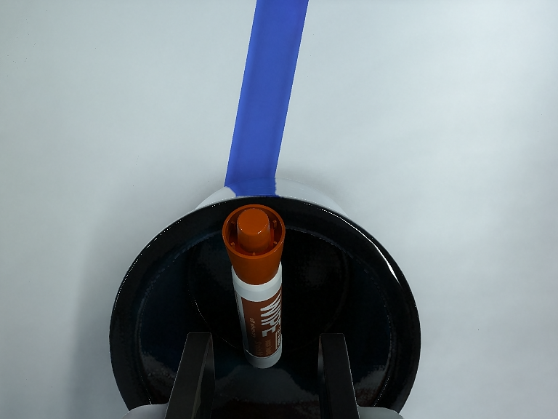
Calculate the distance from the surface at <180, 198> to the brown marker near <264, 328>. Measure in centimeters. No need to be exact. 9
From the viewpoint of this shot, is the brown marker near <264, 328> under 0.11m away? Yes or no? no
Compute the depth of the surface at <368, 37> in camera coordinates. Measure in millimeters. 244
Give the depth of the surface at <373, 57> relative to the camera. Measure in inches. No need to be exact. 10
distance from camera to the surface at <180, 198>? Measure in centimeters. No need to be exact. 26
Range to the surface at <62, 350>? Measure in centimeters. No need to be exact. 27
